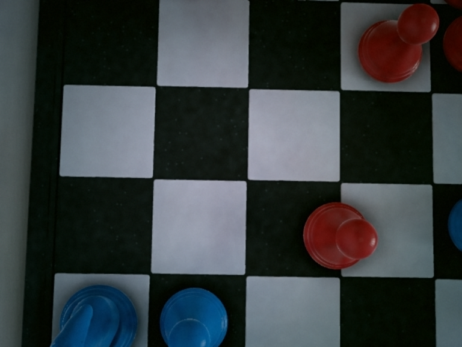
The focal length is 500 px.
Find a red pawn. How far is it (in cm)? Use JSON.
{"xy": [342, 230], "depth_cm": 9.6}
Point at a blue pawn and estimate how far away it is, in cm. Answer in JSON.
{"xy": [193, 321], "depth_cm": 9.5}
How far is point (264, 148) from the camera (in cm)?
11.7
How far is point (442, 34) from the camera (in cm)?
12.1
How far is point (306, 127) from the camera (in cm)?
11.8
